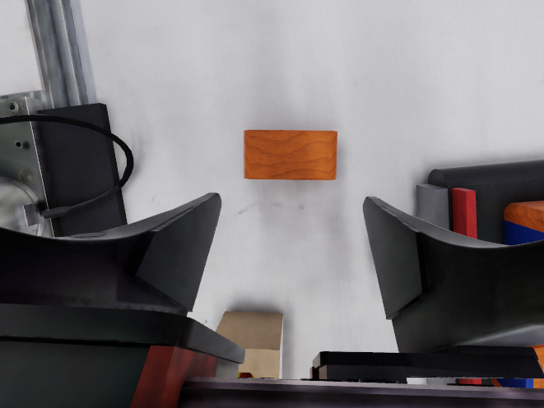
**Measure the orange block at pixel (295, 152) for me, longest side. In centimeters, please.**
6.1 centimeters

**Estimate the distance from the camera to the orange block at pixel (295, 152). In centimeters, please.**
15.7 centimeters

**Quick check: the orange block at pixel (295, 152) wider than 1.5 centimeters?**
yes

